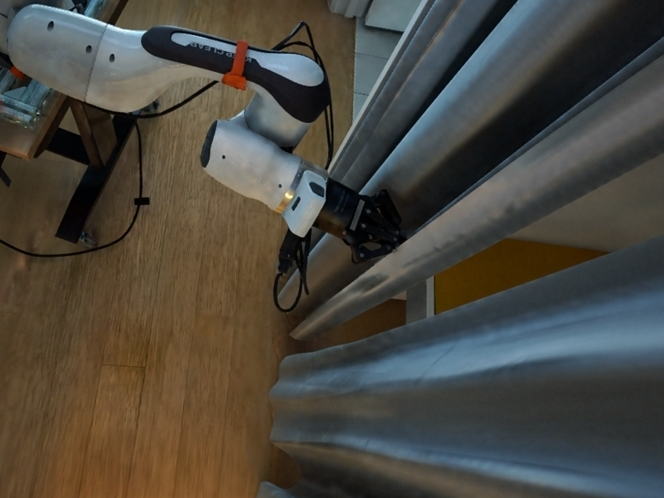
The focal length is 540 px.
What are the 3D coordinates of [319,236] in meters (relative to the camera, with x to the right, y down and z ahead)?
(-0.034, -0.031, 1.396)

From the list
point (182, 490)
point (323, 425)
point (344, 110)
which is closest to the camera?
point (323, 425)

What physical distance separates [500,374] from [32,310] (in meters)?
1.683

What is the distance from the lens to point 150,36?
0.687 metres

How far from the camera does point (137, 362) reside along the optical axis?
1.753 meters

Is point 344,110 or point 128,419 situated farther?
point 344,110

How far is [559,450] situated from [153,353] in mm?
1571

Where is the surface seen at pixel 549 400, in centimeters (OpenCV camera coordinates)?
(16.5, 11.5, 41.8)

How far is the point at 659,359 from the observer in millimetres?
323

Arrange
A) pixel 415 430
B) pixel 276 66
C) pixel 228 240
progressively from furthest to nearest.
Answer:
1. pixel 228 240
2. pixel 276 66
3. pixel 415 430

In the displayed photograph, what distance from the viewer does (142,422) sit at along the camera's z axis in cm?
170.4

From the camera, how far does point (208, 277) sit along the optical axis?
6.219 feet

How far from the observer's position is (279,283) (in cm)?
195.2

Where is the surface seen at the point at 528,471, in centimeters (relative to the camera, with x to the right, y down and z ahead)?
(15.6, 17.7, 43.7)

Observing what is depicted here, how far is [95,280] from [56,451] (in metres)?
0.545

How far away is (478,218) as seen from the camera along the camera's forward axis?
63.0 centimetres

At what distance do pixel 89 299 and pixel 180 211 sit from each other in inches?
17.11

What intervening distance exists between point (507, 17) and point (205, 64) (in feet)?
1.213

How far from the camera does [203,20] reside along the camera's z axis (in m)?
2.205

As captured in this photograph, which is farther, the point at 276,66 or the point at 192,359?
the point at 192,359

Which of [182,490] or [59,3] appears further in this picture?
[182,490]

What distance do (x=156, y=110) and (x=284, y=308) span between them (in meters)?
0.920

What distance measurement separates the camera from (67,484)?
1.603m
